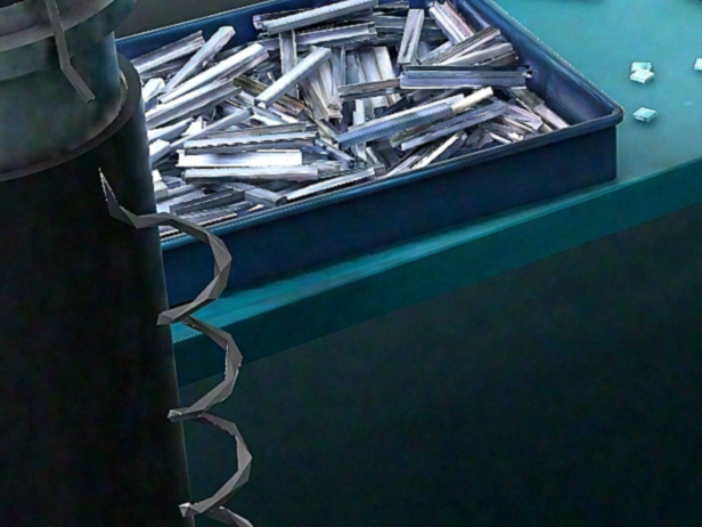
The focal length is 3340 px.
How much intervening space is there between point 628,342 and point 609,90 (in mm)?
1109

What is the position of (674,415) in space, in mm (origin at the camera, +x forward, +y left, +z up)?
(3096, -300, -141)

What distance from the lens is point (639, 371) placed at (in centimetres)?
316.9

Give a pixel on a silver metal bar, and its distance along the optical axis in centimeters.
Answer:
(203, 81), 208.8 centimeters

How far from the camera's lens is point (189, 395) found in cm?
319.5

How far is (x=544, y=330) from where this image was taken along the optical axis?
10.656 feet

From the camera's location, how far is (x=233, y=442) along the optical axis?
311.8cm

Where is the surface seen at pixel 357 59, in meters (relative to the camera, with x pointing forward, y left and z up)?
(2.151, -0.004, 0.131)

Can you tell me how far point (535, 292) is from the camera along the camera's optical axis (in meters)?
3.31

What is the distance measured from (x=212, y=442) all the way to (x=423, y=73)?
110.9 cm

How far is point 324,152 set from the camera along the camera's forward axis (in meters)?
2.02

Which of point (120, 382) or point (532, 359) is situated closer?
point (120, 382)

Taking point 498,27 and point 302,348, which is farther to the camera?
point 302,348

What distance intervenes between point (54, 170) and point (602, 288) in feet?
5.96

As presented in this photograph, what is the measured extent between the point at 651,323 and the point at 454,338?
0.19 m

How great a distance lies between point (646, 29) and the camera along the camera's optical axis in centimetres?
220.1

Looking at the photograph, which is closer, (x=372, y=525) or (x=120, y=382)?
(x=120, y=382)

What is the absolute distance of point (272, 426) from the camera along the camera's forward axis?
313.6cm
